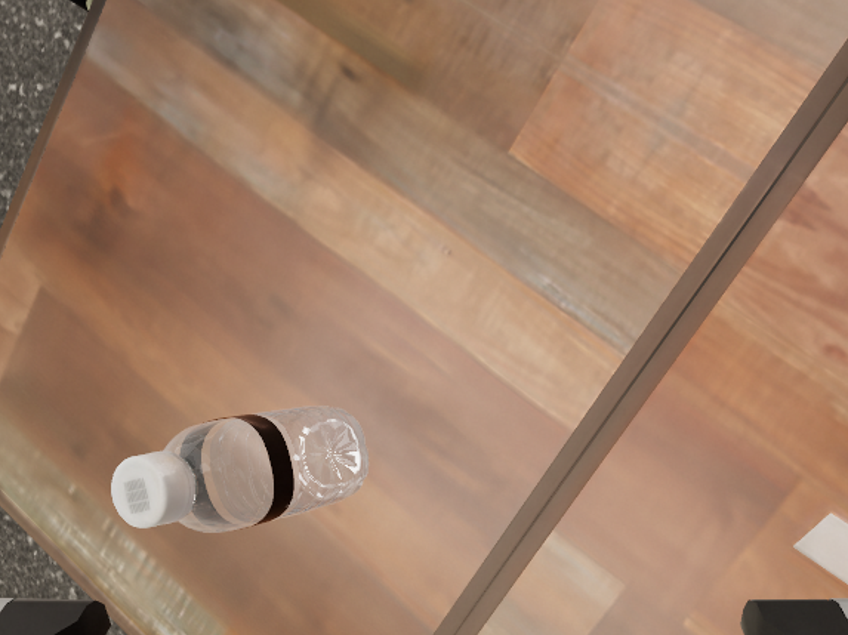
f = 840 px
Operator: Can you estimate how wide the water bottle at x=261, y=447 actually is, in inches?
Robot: 2.2 in
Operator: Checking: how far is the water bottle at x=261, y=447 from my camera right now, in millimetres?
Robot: 412 mm
